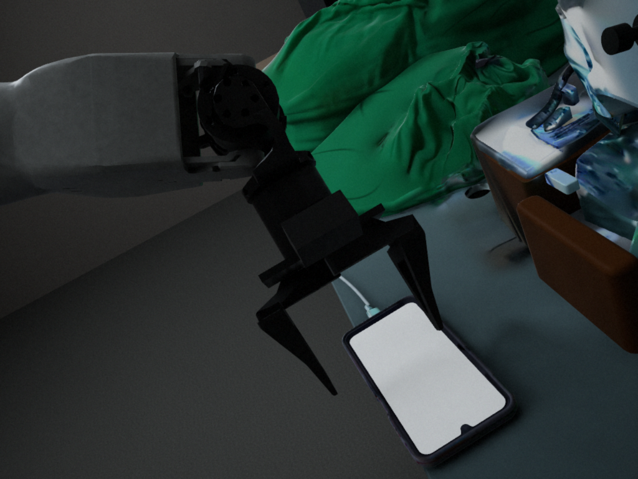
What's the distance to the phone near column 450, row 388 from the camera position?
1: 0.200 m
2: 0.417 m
2: 0.417 m

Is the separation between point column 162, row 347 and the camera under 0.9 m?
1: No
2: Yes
1: No

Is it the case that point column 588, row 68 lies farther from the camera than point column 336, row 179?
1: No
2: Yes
1: No

